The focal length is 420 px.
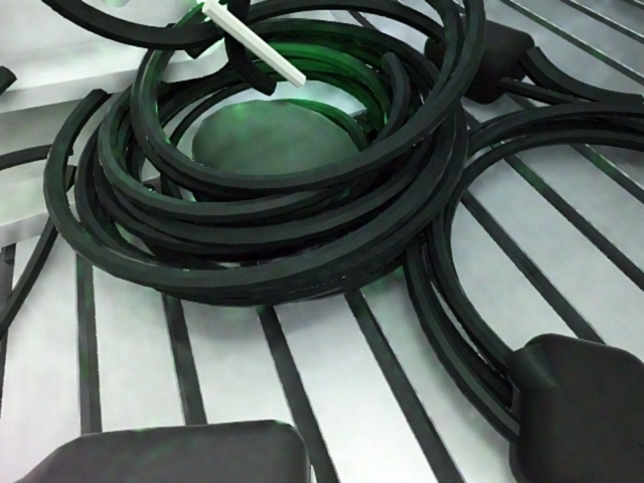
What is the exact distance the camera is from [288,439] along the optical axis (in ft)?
0.25

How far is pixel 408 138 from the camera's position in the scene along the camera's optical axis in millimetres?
123

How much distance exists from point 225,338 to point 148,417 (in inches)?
1.25

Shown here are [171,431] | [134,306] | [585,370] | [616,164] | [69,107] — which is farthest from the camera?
[69,107]

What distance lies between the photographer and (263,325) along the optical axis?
0.483 feet

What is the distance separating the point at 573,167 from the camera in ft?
0.57

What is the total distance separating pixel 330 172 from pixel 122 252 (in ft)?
0.24

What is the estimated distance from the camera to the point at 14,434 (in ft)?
0.41

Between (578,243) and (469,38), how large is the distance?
0.267 ft

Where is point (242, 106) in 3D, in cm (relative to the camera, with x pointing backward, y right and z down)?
(-16.9, -3.2, -5.5)

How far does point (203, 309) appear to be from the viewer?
0.15 m

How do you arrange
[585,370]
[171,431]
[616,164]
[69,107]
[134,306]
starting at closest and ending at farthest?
[171,431] < [585,370] < [134,306] < [616,164] < [69,107]

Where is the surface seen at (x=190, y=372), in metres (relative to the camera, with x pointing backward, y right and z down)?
(-0.139, -0.044, 0.044)

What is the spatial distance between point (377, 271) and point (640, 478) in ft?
0.26

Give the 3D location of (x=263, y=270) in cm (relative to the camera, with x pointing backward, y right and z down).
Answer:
(-11.5, -1.6, 0.8)

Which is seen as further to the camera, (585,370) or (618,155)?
(618,155)

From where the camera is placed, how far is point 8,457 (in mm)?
121

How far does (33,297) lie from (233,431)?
0.12 meters

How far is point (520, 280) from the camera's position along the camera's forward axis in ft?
0.47

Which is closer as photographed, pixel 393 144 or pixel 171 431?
pixel 171 431

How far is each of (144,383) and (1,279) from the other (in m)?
0.08

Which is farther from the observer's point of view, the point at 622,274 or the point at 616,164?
the point at 616,164

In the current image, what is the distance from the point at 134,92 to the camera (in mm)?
170
